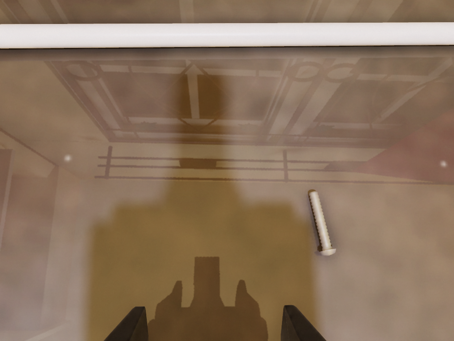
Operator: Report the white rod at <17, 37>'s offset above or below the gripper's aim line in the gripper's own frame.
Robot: 2.6 in up.
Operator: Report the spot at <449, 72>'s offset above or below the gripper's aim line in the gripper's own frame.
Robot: 1.9 in up.
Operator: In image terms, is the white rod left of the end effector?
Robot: Yes.
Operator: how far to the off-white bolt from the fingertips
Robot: About 3.4 in.
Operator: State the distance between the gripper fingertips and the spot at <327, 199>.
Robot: About 4.0 in.
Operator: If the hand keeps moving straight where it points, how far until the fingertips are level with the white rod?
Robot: About 4.9 in.
